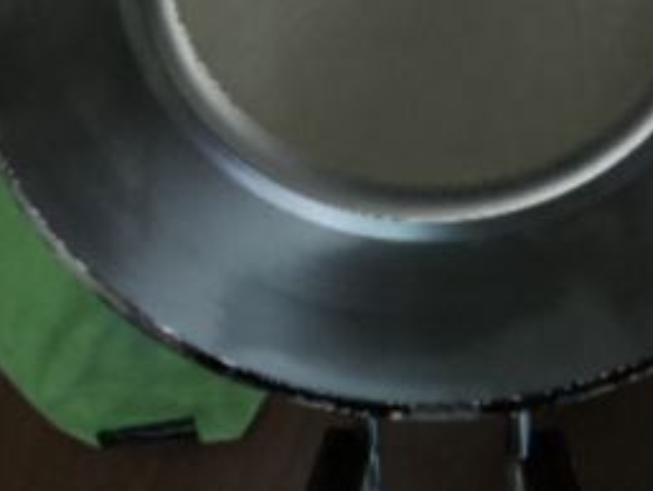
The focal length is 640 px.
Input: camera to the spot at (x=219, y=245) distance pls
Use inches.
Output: Close to 3.5 in.
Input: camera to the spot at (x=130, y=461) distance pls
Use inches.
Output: Close to 11.0 in.
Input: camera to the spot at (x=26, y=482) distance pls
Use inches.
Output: Close to 11.6 in.
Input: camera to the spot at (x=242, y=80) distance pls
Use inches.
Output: Close to 3.7 in.
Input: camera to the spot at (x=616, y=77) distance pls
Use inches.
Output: Close to 3.3 in.
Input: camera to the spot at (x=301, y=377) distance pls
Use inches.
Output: Close to 3.1 in.
